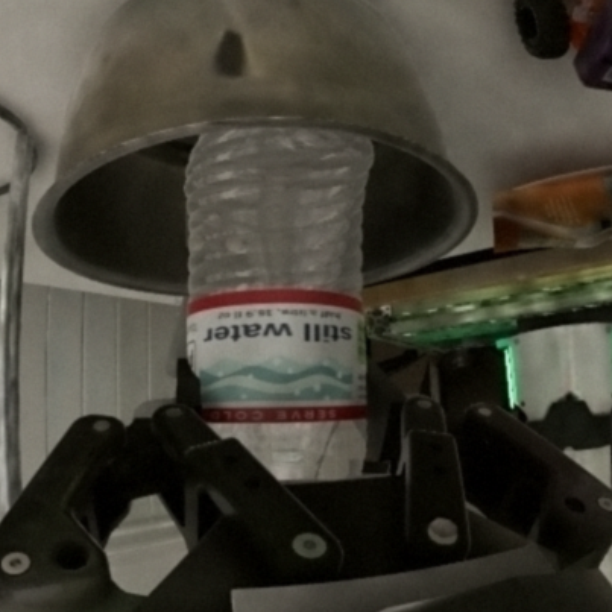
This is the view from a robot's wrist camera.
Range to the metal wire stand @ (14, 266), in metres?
0.173 m
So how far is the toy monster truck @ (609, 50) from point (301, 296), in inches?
5.1 in
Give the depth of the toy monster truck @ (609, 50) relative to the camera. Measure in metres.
0.113 m
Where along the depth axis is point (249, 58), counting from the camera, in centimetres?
10.1 cm
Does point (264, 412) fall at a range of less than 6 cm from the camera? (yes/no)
no
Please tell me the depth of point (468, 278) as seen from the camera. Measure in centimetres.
54.1 cm
